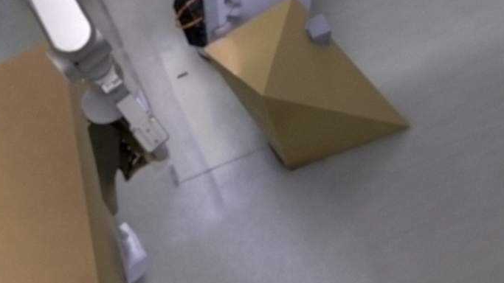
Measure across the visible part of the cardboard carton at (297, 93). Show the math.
Real size ≈ 22.9 cm
Edge pixels: (256, 123), (348, 57)
Size in pixels = √((348 − 256)² + (123 − 57)²) = 113 px
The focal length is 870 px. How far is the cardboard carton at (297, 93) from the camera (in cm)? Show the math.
Depth = focal length × real size ÷ size in pixels = 870 × 22.9 ÷ 113 = 176.3 cm
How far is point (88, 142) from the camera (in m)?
1.773
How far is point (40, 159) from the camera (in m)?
1.617
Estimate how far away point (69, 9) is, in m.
1.182
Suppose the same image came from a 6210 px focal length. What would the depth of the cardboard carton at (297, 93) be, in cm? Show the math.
Depth = focal length × real size ÷ size in pixels = 6210 × 22.9 ÷ 113 = 1258.5 cm
